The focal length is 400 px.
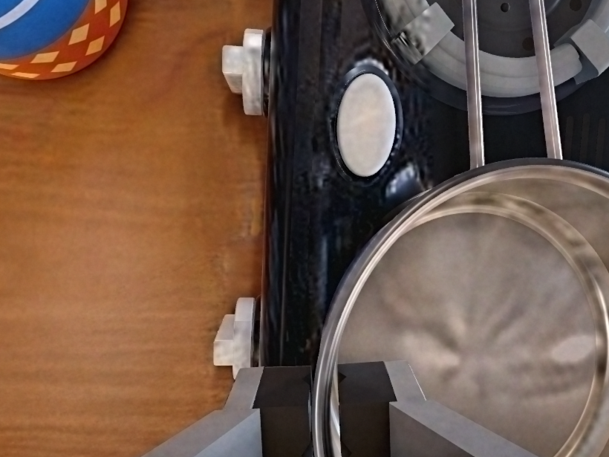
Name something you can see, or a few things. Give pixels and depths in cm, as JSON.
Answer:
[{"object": "white stove button", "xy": [359, 146], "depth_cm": 11.5}]

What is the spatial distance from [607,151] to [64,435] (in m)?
0.223

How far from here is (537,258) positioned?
0.112m

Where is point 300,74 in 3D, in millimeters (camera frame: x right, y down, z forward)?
(-1, -44, 113)

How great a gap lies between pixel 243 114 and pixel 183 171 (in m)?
0.032

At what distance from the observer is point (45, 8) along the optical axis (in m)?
0.110

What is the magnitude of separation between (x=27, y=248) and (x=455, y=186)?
0.155 metres

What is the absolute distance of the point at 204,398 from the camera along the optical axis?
168mm

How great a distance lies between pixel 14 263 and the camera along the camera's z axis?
6.18 inches

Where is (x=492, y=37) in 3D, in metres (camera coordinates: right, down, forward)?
(0.057, -0.058, 0.115)

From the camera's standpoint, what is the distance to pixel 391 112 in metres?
0.114

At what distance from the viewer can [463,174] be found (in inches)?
3.11

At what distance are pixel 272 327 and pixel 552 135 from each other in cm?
9.0

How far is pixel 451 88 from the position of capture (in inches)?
4.60

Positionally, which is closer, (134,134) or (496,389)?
(496,389)

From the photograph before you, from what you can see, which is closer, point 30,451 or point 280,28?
point 280,28

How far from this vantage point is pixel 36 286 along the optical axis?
0.159 metres
